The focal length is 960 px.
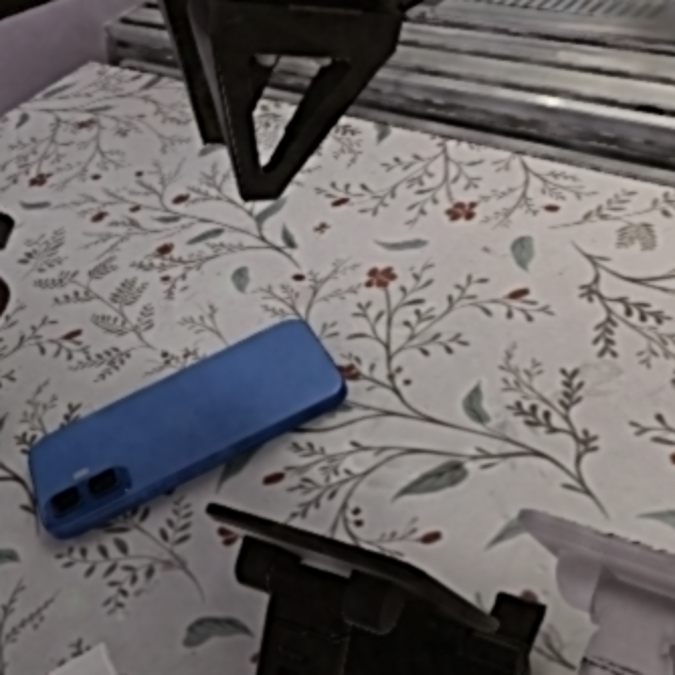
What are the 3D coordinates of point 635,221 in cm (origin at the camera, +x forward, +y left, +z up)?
(47.7, -14.7, 5.5)

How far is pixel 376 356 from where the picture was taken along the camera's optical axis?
0.454 meters

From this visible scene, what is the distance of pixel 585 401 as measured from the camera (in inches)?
15.37

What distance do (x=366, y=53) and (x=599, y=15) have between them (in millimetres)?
357

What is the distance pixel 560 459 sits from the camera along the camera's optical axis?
0.369 m

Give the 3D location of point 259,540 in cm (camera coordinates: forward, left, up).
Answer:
(25.8, 2.1, -5.6)

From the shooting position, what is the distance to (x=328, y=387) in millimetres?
433

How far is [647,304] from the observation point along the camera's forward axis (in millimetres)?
426

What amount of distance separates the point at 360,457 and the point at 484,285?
11.9 cm

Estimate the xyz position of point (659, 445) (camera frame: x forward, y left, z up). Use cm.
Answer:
(36.0, -12.4, -4.1)

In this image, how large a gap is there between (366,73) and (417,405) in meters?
0.138

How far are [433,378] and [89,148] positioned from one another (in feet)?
1.352

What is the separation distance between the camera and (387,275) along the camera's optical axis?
0.504m

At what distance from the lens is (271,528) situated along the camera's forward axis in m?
0.245

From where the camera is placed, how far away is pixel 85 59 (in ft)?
3.116

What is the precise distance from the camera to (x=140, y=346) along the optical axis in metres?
0.520

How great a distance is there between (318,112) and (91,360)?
8.75 inches
